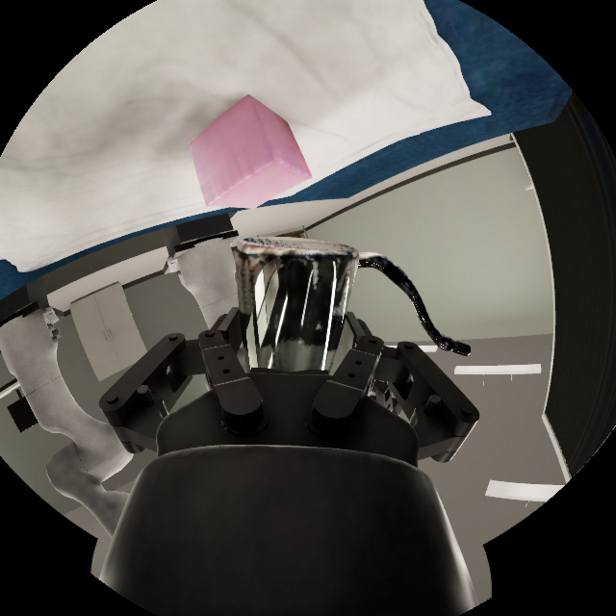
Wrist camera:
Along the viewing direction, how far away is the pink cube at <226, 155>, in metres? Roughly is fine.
~0.14 m

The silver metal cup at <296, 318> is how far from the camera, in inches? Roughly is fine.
~4 in

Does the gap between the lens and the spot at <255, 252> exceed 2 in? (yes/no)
yes

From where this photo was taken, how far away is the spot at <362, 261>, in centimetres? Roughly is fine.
~12 cm

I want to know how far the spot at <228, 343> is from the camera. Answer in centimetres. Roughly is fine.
~12 cm

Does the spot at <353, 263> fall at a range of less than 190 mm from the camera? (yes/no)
yes

